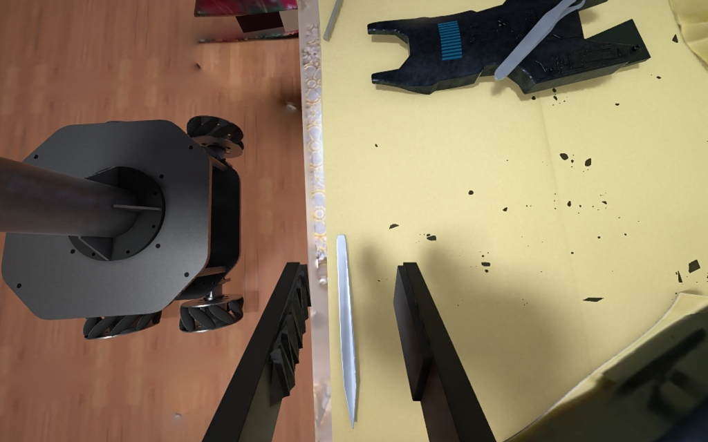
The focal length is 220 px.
- Please compare pixel (684, 366) and pixel (548, 5) and say which is nearer to the camera.
- pixel (684, 366)
- Estimate, in the real 3D scene, the distance from the silver straight tweezers at (348, 329) to the curved silver tweezers at (562, 7). I need it in centimeters.
- approximately 32.2cm
- What is the distance between pixel (592, 406) and pixel (547, 39), measured point to point? I need it in centimeters.
- approximately 29.9cm
